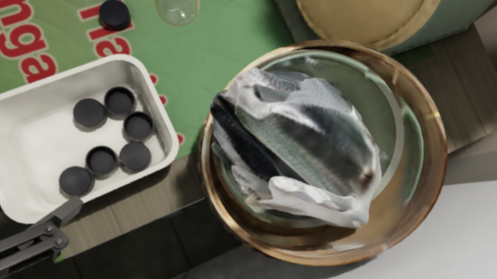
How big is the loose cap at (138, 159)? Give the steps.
Physical span ≈ 4.2 cm
Opposite edges: (124, 145), (146, 167)
Apparent span = √((146 − 124)² + (167 − 145)²) = 31 px
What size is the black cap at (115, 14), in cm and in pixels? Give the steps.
Physical span ≈ 4.0 cm
Opposite edges: (102, 22), (127, 8)
Apparent span = √((127 − 102)² + (22 − 8)²) = 29 px
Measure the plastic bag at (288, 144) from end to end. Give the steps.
Physical span ≈ 16.3 cm
Opposite edges: (213, 131), (379, 160)
Apparent span = √((379 − 213)² + (160 − 131)²) = 169 px
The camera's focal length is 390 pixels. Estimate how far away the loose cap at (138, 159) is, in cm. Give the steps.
Depth = focal length × physical span / apparent span = 390 × 4.2 / 31 = 52.8 cm
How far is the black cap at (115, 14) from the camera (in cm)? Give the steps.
Depth = focal length × physical span / apparent span = 390 × 4.0 / 29 = 53.8 cm
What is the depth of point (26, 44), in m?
0.547
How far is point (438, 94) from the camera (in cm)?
65.7
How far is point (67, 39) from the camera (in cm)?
55.7
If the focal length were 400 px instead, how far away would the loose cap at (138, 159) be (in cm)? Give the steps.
Depth = focal length × physical span / apparent span = 400 × 4.2 / 31 = 54.2 cm
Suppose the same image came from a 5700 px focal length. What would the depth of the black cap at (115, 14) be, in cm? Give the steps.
Depth = focal length × physical span / apparent span = 5700 × 4.0 / 29 = 786.2 cm
